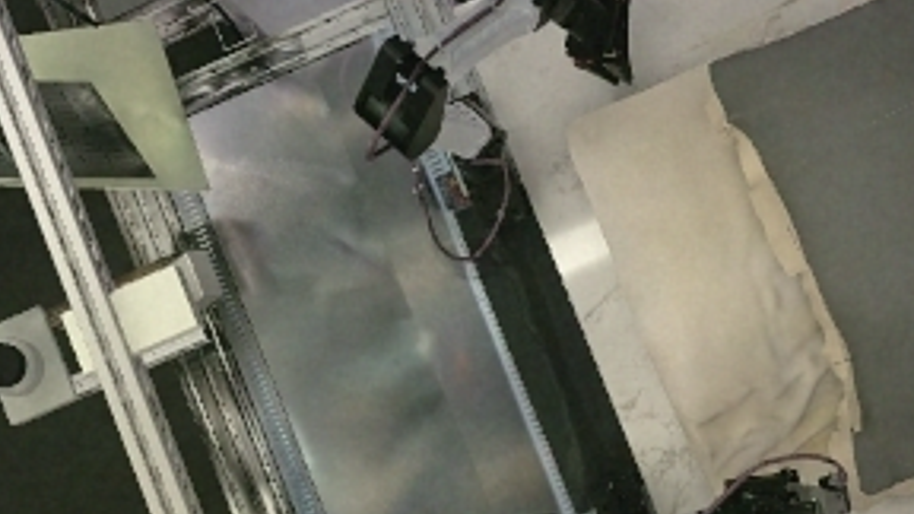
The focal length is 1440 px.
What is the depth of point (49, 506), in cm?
301.5
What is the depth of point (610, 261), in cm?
215.3
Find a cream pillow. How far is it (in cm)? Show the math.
Location: (693, 280)
Opposite edges: (632, 316), (773, 256)
Size in the image = √((773 − 632)² + (316 − 256)²) = 153 px
True size ≈ 21.9 cm
Depth = focal length × true size ÷ size in the image = 1440 × 21.9 ÷ 153 = 206.1 cm
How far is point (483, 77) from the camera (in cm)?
217.8
